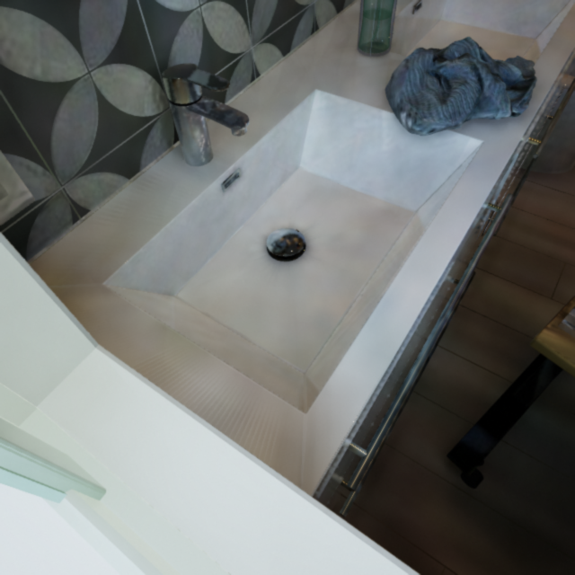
Compared to the faucet handle at (182, 82), how much farther from the lens is the point at (457, 44)?
A) 16.1 cm
B) 8.1 cm
A) 16.1 cm
Compared to the chrome tap at (200, 143), how much farther from the lens is the pump bottle at (372, 42)?
A) 30.4 cm
B) 11.2 cm
C) 50.0 cm
D) 18.4 cm
D) 18.4 cm
Compared to the point at (331, 367), how much farther from the lens is the point at (514, 137)?
A) 20.0 cm
B) 6.8 cm
C) 11.7 cm
A) 20.0 cm
Compared to the point at (325, 119), how much farther from the lens is the point at (570, 130)?
A) 148.7 cm
B) 91.0 cm
C) 243.1 cm
B) 91.0 cm
